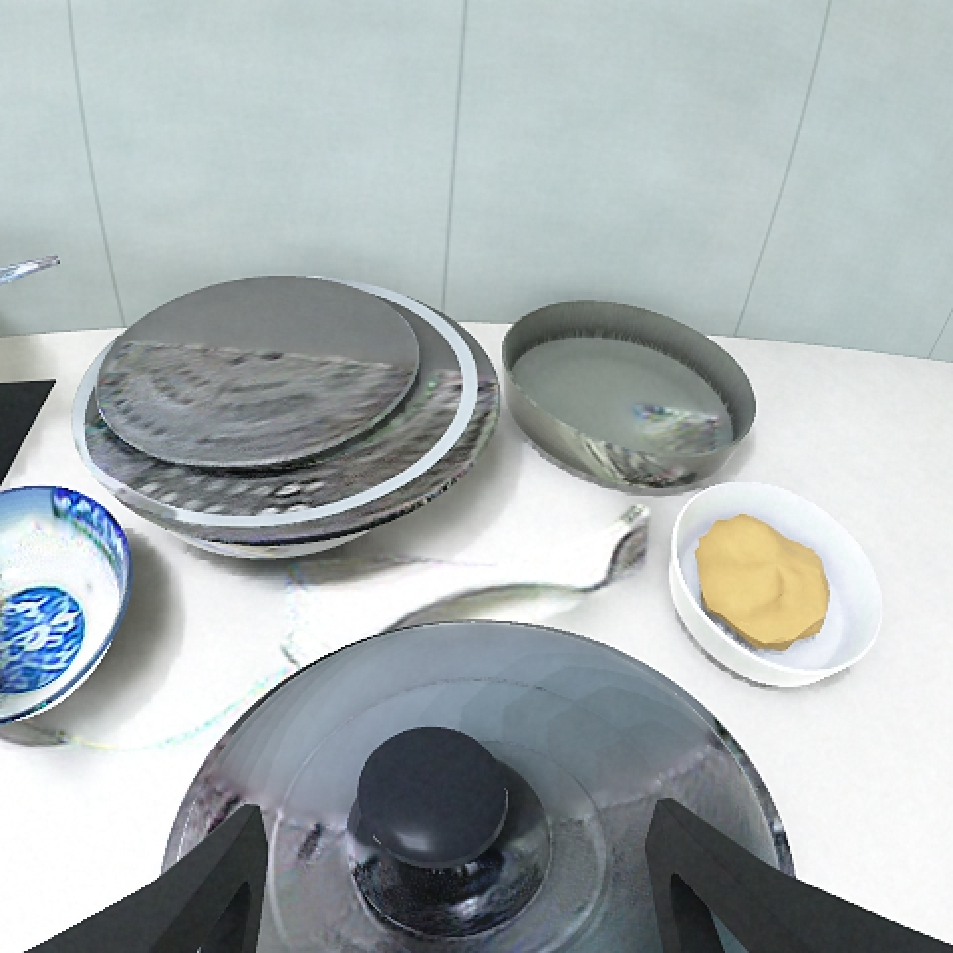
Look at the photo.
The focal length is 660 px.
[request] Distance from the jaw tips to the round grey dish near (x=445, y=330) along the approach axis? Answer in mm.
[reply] 377 millimetres
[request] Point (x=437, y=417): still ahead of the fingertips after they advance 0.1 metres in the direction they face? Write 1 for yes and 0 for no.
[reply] 1
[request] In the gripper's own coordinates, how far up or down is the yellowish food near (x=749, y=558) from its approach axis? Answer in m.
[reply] 0.059 metres down
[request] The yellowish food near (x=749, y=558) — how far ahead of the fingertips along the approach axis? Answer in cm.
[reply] 25.2 centimetres
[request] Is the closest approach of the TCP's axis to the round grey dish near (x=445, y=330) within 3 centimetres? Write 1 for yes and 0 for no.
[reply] 0
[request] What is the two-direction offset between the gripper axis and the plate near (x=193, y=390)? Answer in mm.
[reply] 148 millimetres left; 37 millimetres up
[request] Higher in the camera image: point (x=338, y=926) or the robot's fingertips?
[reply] the robot's fingertips
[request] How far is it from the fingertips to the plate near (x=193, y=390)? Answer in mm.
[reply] 329 millimetres
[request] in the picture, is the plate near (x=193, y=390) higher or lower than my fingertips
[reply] higher
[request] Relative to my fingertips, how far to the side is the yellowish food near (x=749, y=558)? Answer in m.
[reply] 0.191 metres right
